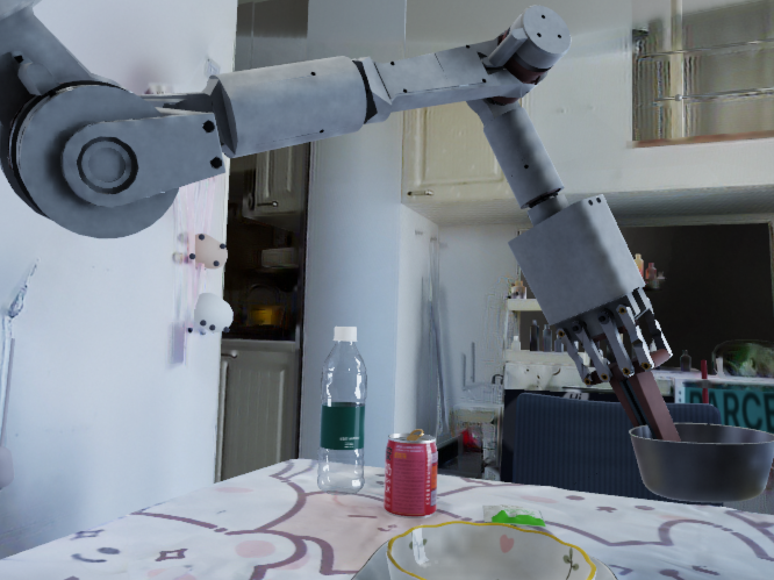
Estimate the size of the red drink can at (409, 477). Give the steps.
True size ≈ 10.2 cm
Endpoints: (409, 518), (411, 431)
Size in pixels = √((411 - 409)² + (518 - 431)²) = 87 px
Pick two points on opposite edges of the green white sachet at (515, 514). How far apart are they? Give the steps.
True size ≈ 6.9 cm
Endpoints: (483, 512), (542, 517)
Size in pixels = √((542 - 483)² + (517 - 512)²) = 59 px
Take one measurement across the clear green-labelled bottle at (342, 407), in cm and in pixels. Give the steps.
True size ≈ 20.2 cm
Endpoints: (340, 495), (344, 340)
Size in pixels = √((344 - 340)² + (495 - 340)²) = 155 px
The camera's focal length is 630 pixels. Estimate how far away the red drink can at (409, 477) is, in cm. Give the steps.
Depth = focal length × true size / size in pixels = 630 × 10.2 / 87 = 73.9 cm
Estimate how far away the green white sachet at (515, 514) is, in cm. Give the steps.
Depth = focal length × true size / size in pixels = 630 × 6.9 / 59 = 73.7 cm
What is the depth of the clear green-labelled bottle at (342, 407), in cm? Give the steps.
Depth = focal length × true size / size in pixels = 630 × 20.2 / 155 = 82.1 cm
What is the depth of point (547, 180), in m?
0.519
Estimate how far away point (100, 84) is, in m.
0.286
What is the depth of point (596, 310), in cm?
50.9
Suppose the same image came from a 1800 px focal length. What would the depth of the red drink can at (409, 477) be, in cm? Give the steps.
Depth = focal length × true size / size in pixels = 1800 × 10.2 / 87 = 211.0 cm
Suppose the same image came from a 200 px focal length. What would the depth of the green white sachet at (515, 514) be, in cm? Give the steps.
Depth = focal length × true size / size in pixels = 200 × 6.9 / 59 = 23.4 cm
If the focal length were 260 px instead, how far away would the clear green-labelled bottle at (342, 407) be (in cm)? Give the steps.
Depth = focal length × true size / size in pixels = 260 × 20.2 / 155 = 33.9 cm
